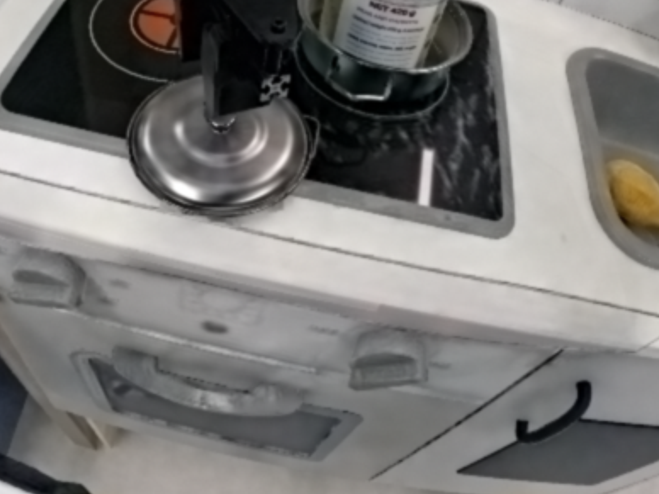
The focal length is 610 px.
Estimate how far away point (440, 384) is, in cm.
34.5
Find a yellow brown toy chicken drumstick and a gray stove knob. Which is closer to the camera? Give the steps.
Yellow brown toy chicken drumstick: pixel (646, 204), depth ≈ 36.4 cm
Gray stove knob: pixel (372, 359), depth ≈ 29.3 cm
Comparison: 29.3 < 36.4
Answer: gray stove knob
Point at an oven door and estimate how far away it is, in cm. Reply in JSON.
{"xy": [238, 384], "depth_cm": 39.5}
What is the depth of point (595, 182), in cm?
31.0
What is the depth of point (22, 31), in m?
0.332
